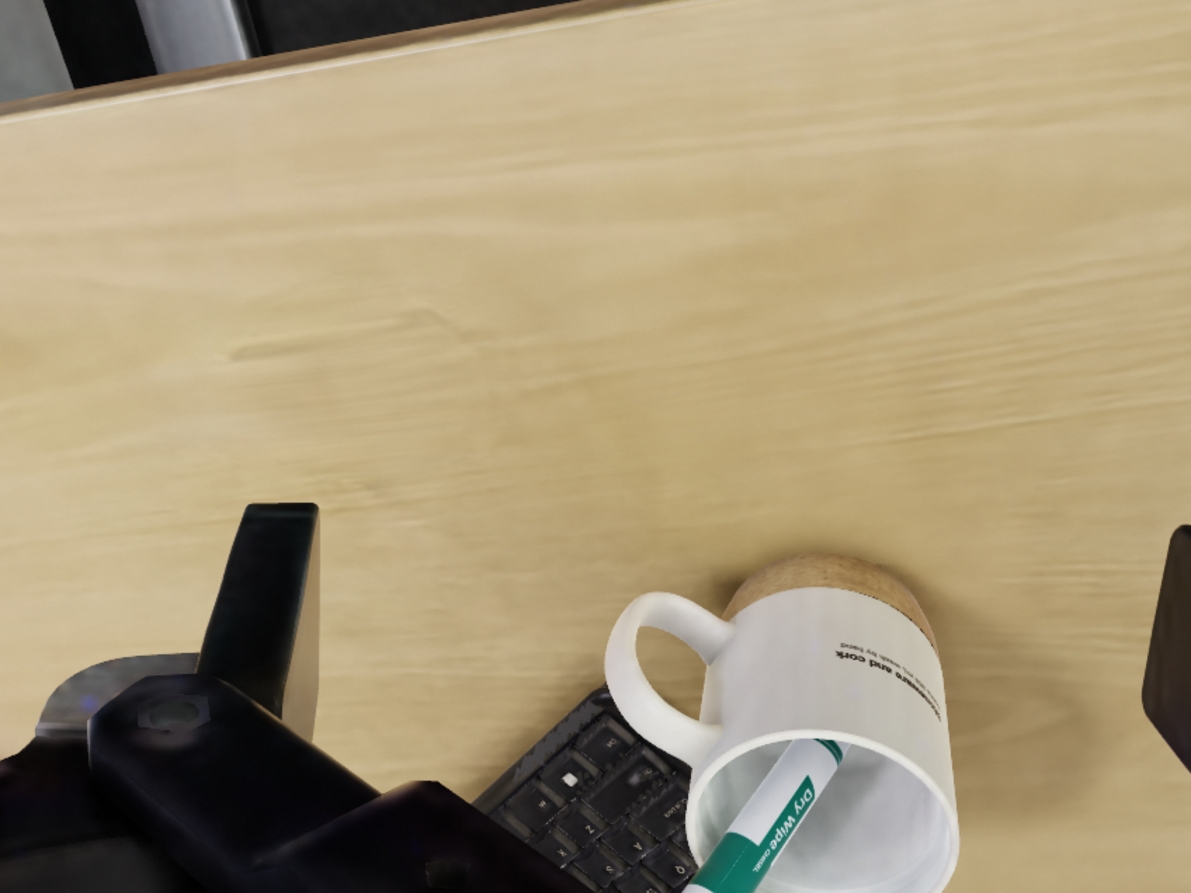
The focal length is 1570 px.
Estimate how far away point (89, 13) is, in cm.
140.6
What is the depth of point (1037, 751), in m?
0.621
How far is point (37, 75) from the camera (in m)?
1.352
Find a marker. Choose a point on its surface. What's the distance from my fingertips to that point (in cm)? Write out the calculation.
Where the fingertips would meet: pixel (718, 542), depth ≈ 17.2 cm
Marker: pixel (759, 837), depth ≈ 52.6 cm
Ahead = object depth − fingertip depth = 52.6 − 17.2 = 35.4 cm
Right of the fingertips ≈ 6.9 cm
Down from the fingertips ≈ 14.2 cm
Straight-line distance = √(ahead² + right² + down²) = √(35.4² + 6.9² + 14.2²) = 38.8 cm
